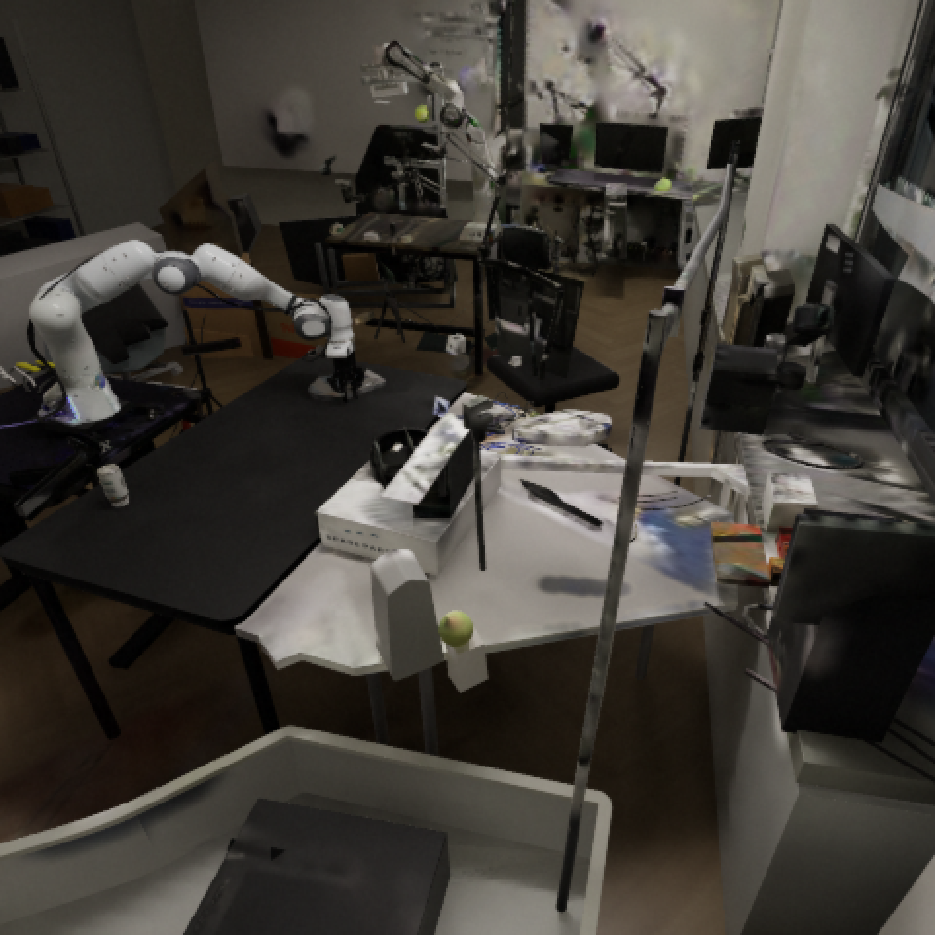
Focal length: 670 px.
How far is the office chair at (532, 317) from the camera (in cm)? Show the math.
Physical span ≈ 76.1 cm
Edge pixels: (501, 234), (564, 400)
Span in the image = √((564 − 501)² + (400 − 234)²) = 178 px
Distance = focal length × physical span ÷ span in the image = 670 × 76.1 ÷ 178 = 286.4 cm
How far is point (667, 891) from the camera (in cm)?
170.0
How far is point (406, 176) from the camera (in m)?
3.665
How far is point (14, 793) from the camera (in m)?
1.860
